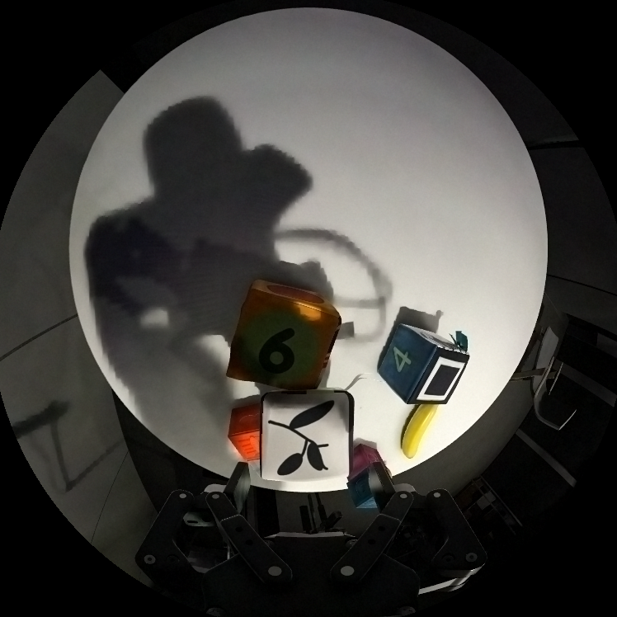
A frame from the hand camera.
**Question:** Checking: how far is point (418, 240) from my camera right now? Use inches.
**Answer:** 9.9

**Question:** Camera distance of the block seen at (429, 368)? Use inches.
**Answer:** 8.2

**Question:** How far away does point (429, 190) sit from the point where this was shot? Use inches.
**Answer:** 9.2

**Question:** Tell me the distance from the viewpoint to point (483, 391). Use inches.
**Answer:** 15.1

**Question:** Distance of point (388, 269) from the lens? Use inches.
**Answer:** 10.0

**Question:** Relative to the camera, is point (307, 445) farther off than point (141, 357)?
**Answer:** no

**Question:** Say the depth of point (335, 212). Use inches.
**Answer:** 8.8

